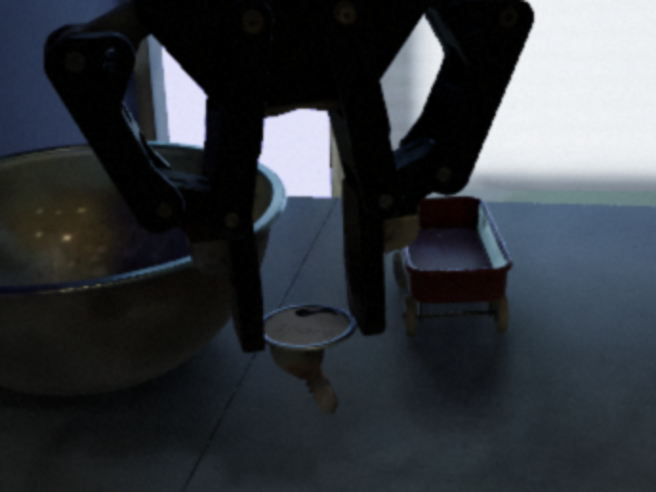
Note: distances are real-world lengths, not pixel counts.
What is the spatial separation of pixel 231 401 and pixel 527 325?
0.509 feet

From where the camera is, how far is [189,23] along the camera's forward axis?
10.91 inches

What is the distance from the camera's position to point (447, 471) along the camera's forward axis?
407 millimetres

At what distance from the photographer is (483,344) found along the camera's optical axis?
503 millimetres

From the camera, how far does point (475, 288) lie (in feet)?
1.588

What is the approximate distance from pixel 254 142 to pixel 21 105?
55.2 cm

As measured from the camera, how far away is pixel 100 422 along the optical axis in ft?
1.468

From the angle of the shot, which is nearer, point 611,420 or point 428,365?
point 611,420

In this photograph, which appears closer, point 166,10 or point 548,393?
point 166,10

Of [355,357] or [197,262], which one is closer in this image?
[197,262]

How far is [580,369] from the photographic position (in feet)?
1.568

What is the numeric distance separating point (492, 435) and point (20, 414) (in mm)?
204

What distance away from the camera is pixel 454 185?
12.16 inches

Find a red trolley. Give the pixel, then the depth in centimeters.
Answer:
(443, 245), 55.2 centimeters

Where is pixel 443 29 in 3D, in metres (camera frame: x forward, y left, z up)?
(0.304, -0.033, 0.062)

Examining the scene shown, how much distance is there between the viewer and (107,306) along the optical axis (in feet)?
1.336

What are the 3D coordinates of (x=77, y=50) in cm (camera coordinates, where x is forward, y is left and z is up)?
(27.0, 6.5, 5.1)

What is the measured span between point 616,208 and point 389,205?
39.3 centimetres
